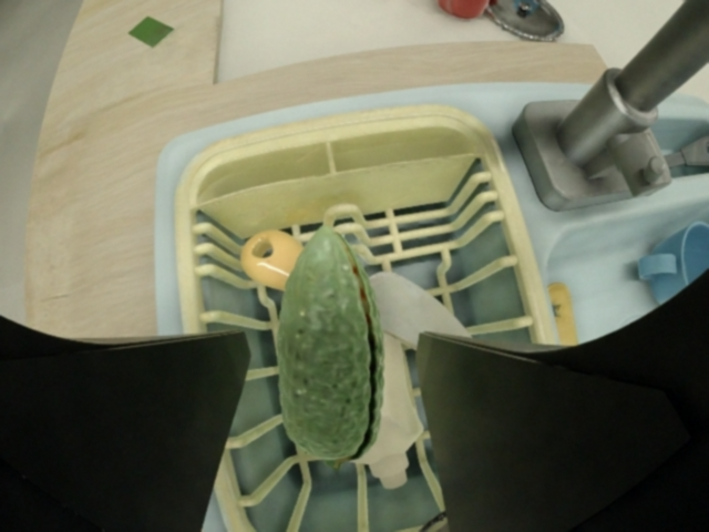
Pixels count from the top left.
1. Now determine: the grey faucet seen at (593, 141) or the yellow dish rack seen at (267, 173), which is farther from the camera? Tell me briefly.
The yellow dish rack, by depth.
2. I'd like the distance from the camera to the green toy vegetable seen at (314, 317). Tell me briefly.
12.2 cm, roughly.
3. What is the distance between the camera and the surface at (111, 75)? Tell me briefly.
27.8 cm from the camera.
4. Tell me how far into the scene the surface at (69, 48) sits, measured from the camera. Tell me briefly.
I'd estimate 29.7 cm.
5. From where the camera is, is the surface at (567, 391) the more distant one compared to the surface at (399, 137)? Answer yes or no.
No.
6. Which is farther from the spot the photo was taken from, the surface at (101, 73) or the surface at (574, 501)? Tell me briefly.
It's the surface at (101, 73).
